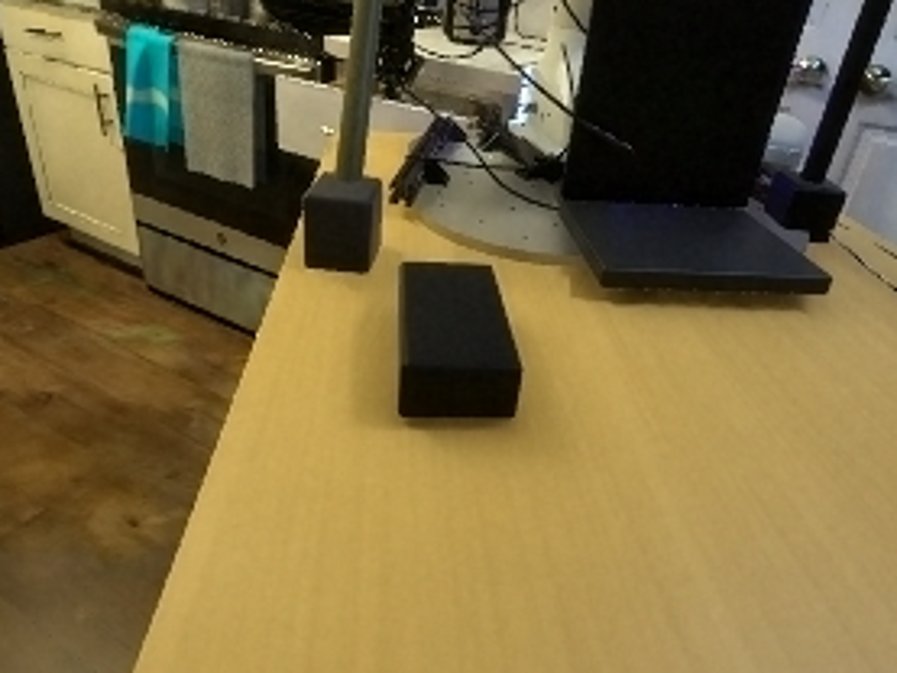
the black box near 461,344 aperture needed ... 7 cm
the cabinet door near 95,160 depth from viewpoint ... 196 cm
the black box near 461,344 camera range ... 39 cm
